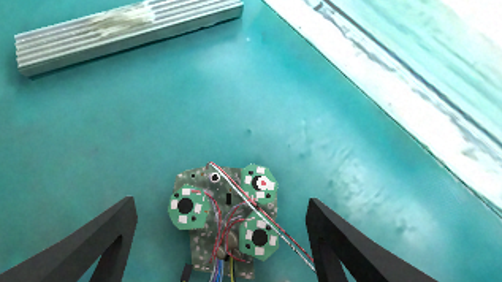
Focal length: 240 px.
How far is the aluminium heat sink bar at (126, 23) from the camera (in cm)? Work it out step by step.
Physical size ≈ 2.9 cm
Edges: (122, 6), (134, 50)
Apparent size = sqrt((134 - 122)^2 + (50 - 6)^2) = 46 px
Distance from the camera = focal length * physical size / apparent size = 240 * 2.9 / 46 = 15.1 cm
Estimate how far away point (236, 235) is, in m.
0.124
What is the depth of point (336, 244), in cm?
7.9
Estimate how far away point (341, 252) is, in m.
0.076
